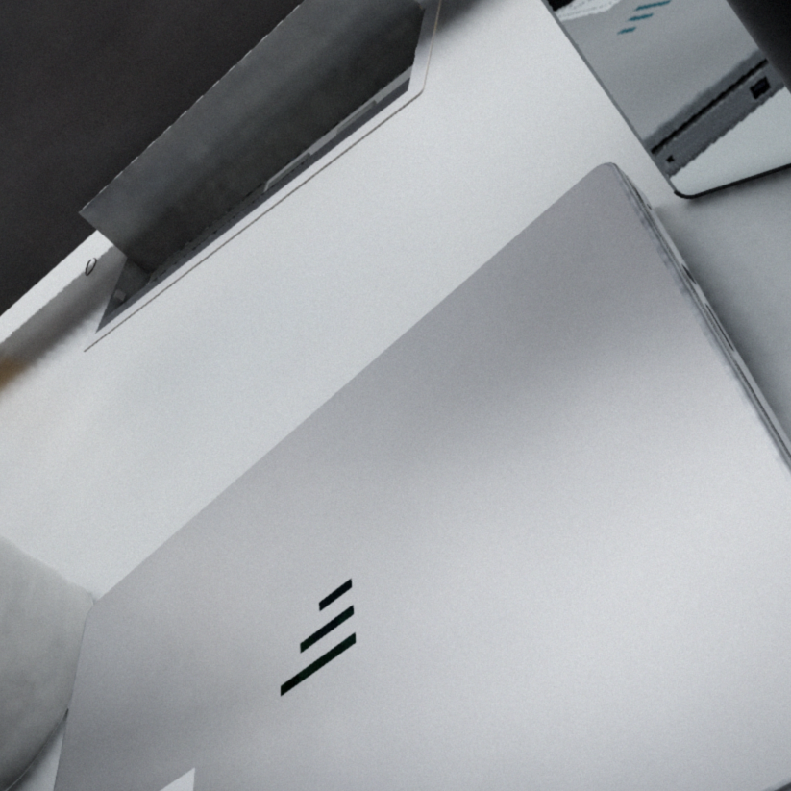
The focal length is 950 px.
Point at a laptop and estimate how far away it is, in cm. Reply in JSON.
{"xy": [366, 654], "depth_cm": 29.0}
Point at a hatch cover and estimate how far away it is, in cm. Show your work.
Location: (269, 96)
Edge pixels: (223, 76), (296, 154)
Size in pixels = √((296 - 223)² + (154 - 76)²) = 107 px
Physical size ≈ 7.5 cm
Depth = focal length · physical size / size in pixels = 950 · 7.5 / 107 = 66.6 cm
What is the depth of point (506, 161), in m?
0.44
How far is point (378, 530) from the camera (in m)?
0.32
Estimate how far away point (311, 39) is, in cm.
65.2
